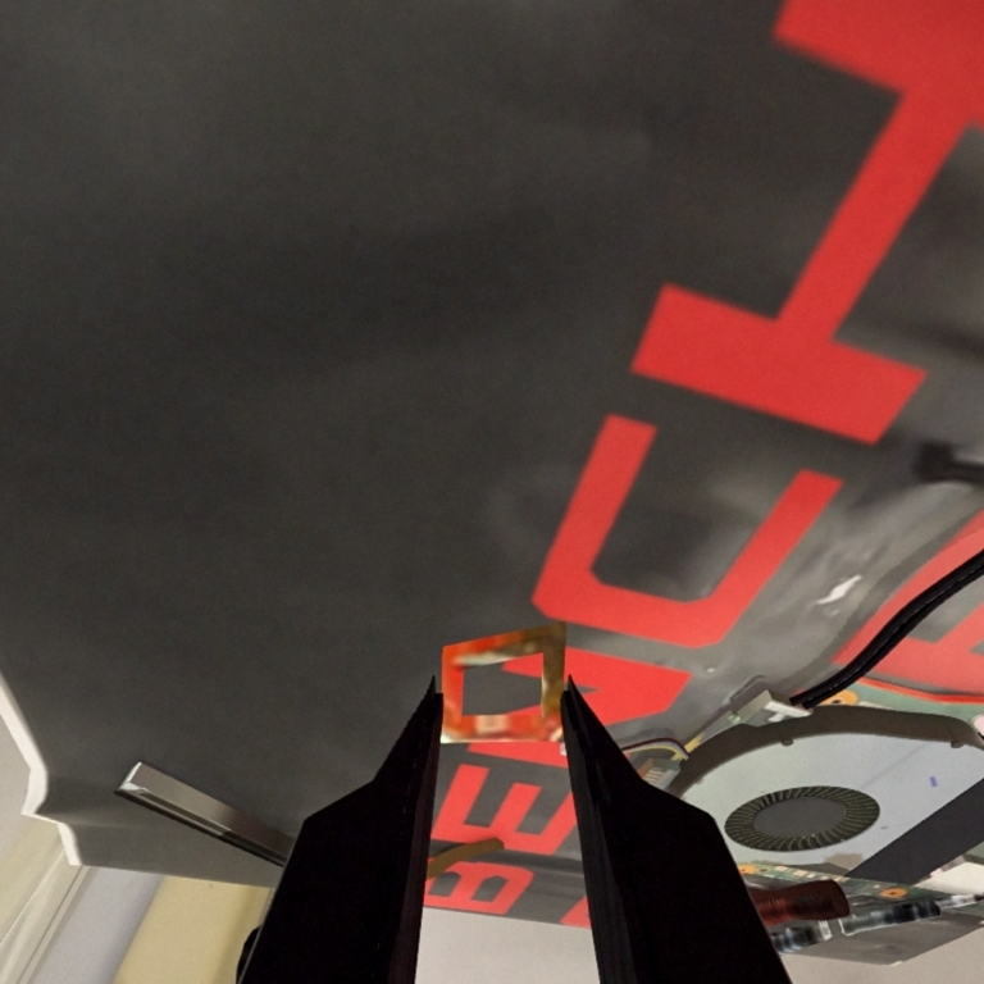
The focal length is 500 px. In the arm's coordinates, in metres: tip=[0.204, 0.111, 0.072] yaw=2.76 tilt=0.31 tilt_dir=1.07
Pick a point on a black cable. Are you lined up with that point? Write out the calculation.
Black cable: pixel (974, 566)
Going straight down, the gripper lands at: (504, 580)
Error right in the picture ≈ 0.092 m
Error up in the picture ≈ 0.015 m
Picture right, in the arm's axes = (cos(yaw), sin(yaw)) = (cos(2.76), sin(2.76)) = (-0.928, 0.372)
Picture up, in the arm's axes = (-sin(yaw), cos(yaw)) = (-0.372, -0.928)
Move = error right × picture right + error up × picture up = 0.092 × (-0.928, 0.372) + 0.015 × (-0.372, -0.928) = (-0.091, 0.020) m
New position = tip + move = (0.204, 0.111) + (-0.091, 0.020) = (0.113, 0.131) m
Distance to move = √((-0.091)² + 0.020²) = 0.093 m
Lined up (within 0.02 m)? 0.093 ≥ 0.02, so no
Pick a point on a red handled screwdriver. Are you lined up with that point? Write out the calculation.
Red handled screwdriver: pixel (825, 896)
Going straight down, the gripper lands at: (504, 580)
Error right in the picture ≈ 0.125 m
Error up in the picture ≈ -0.153 m
Picture right, in the arm's axes = (cos(yaw), sin(yaw)) = (cos(2.76), sin(2.76)) = (-0.928, 0.372)
Picture up, in the arm's axes = (-sin(yaw), cos(yaw)) = (-0.372, -0.928)
Move = error right × picture right + error up × picture up = 0.125 × (-0.928, 0.372) + (-0.153) × (-0.372, -0.928) = (-0.059, 0.188) m
New position = tip + move = (0.204, 0.111) + (-0.059, 0.188) = (0.145, 0.299) m
Distance to move = √((-0.059)² + 0.188²) = 0.197 m
Lined up (within 0.02 m)? 0.197 ≥ 0.02, so no
